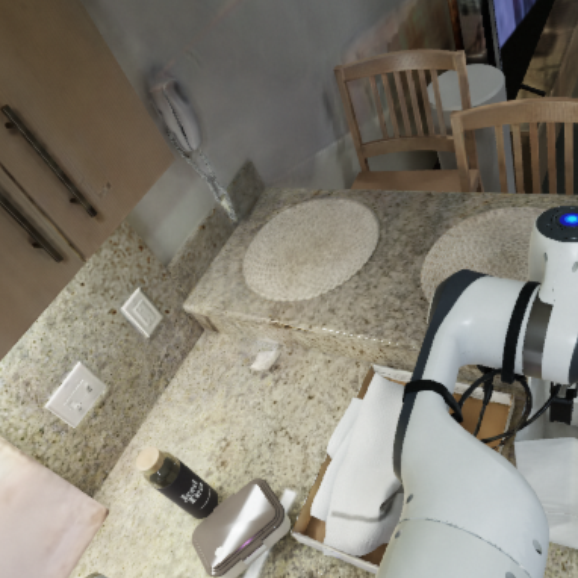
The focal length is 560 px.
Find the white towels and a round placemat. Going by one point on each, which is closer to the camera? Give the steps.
White towels: pixel (341, 441), depth ~ 117.8 cm
Round placemat: pixel (339, 250), depth ~ 146.5 cm
Depths: 117.8 < 146.5
Closer to the camera: white towels
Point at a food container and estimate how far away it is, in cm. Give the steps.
Position in the image: (253, 528)
Edge pixels: (201, 563), (277, 497)
Apparent size = sqrt((277 - 201)**2 + (563 - 497)**2) = 101 px
Real size ~ 18.6 cm
Depth = focal length * real size / apparent size = 560 * 18.6 / 101 = 103.1 cm
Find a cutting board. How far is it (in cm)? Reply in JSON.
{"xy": [5, 497], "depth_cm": 112.5}
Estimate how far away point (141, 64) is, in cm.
134.2
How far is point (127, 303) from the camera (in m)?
1.360
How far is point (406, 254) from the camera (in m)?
1.383
